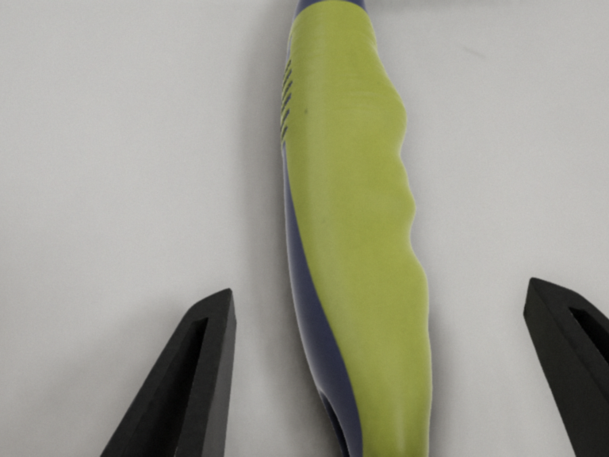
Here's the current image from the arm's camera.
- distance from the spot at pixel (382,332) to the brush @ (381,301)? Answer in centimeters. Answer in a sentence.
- Between the spot at pixel (382,332) and the brush @ (381,301), the distance is 0.6 cm.
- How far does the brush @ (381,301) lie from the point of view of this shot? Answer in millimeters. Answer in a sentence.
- Relative to the camera, the brush @ (381,301) sits at a depth of 121 mm.
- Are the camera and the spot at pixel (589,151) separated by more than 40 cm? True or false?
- False
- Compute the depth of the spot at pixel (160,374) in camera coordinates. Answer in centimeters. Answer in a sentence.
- Measured from the camera, the spot at pixel (160,374) is 9.8 cm away.
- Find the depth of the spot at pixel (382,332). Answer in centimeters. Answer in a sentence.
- The camera sees the spot at pixel (382,332) at a depth of 11.8 cm.
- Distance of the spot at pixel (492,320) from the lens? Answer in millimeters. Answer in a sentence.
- The spot at pixel (492,320) sits 150 mm from the camera.
